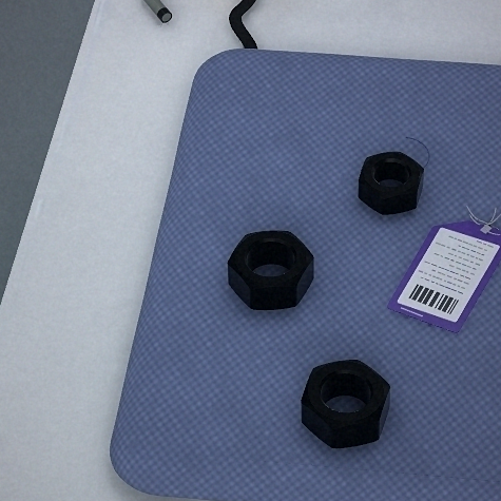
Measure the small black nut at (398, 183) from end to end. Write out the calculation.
Real size ~ 4.8 cm
Opposite edges: (358, 183), (422, 183)
Size in the image = 422 - 358 = 64 px
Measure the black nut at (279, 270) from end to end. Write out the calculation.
Real size ~ 6.2 cm
Opposite edges: (227, 270), (314, 270)
Size in the image = 314 - 227 = 87 px
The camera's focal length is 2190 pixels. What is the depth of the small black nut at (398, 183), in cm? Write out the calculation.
Depth = focal length * real size / size in the image = 2190 * 4.8 / 64 = 164.2 cm
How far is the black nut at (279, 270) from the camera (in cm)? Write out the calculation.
Depth = focal length * real size / size in the image = 2190 * 6.2 / 87 = 156.1 cm
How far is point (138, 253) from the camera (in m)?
1.642
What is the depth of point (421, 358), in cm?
153.4
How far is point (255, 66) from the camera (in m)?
1.733
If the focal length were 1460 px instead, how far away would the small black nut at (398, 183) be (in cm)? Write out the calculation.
Depth = focal length * real size / size in the image = 1460 * 4.8 / 64 = 109.5 cm
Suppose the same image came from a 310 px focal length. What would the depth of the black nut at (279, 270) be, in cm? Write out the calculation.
Depth = focal length * real size / size in the image = 310 * 6.2 / 87 = 22.1 cm
